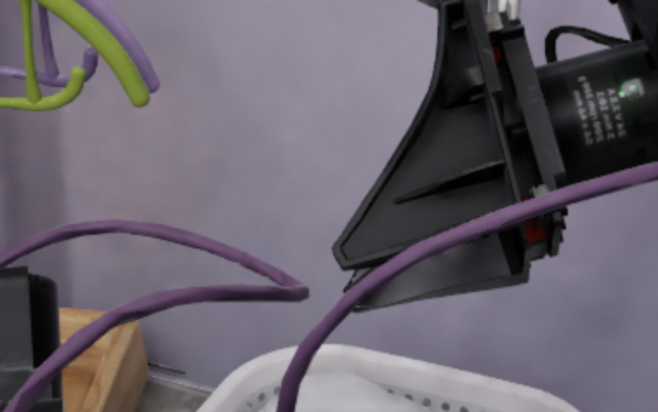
**Question:** Which is at a greater distance from the camera, the surface at (478, 249) or the surface at (356, 98)? Answer in a sentence.
**Answer:** Comparing the surface at (356, 98) and the surface at (478, 249), the more distant object is the surface at (356, 98).

**Question:** Camera distance of the green hanger at (73, 11)? Roughly is fine. Answer in a sentence.
**Answer:** The depth at the green hanger at (73, 11) is 103 cm.

**Question:** What's the camera's distance to the surface at (169, 320)? Roughly is fine. Answer in a sentence.
**Answer:** The distance between the lens and the surface at (169, 320) is 152 cm.

**Question:** Distance of the surface at (268, 298) from the lens? Roughly is fine. Answer in a sentence.
**Answer:** The estimated depth of the surface at (268, 298) from the camera is 92 cm.

**Question:** Which of the surface at (452, 216) and the surface at (493, 353) is at the greater distance from the camera? Answer in a sentence.
**Answer:** Measured from the camera, the farther of the surface at (452, 216) and the surface at (493, 353) is the surface at (493, 353).

**Question:** What's the distance to the surface at (554, 265) from the camera position? Roughly is fine. Answer in a sentence.
**Answer:** The distance from the camera to the surface at (554, 265) is 137 cm.

